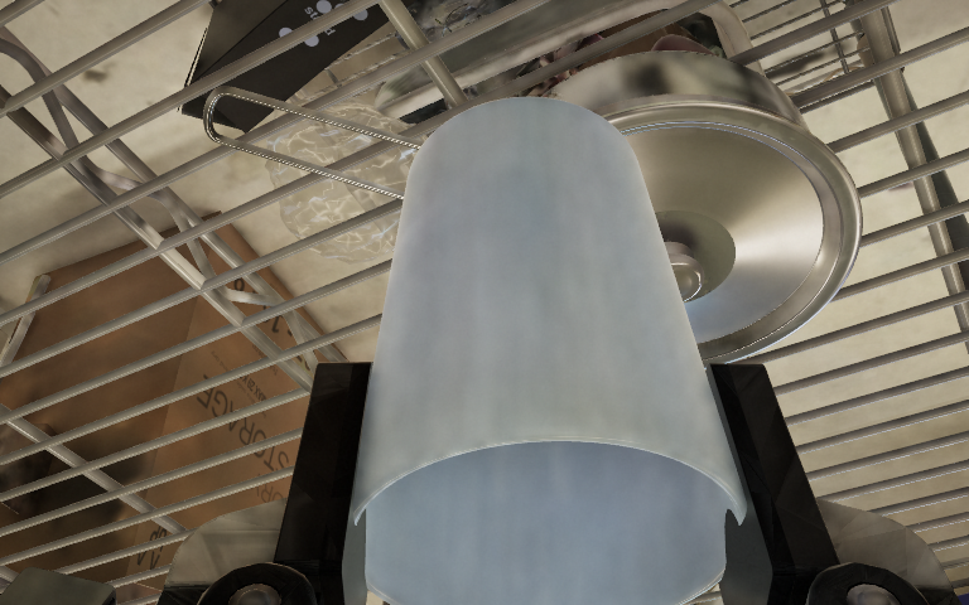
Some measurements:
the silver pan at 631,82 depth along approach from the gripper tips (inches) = 4.6
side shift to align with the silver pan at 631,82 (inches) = 1.1 to the right
